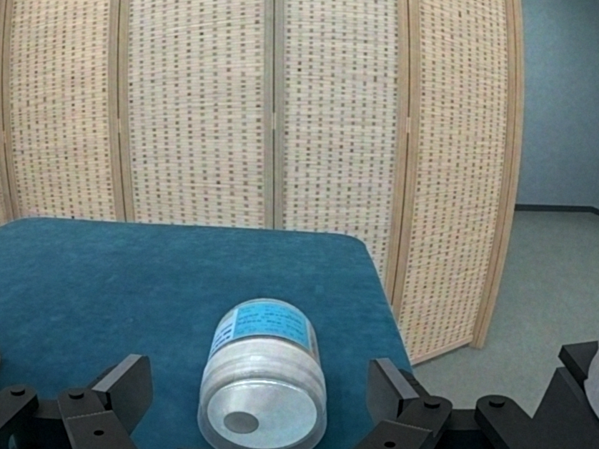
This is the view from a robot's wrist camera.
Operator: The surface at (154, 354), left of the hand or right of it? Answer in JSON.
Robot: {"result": "left"}
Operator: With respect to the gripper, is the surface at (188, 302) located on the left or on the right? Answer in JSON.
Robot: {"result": "left"}
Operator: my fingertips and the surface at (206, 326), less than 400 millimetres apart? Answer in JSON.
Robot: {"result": true}
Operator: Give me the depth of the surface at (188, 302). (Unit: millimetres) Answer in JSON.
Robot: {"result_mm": 360}
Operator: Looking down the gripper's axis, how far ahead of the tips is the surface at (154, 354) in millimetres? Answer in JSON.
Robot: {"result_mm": 138}
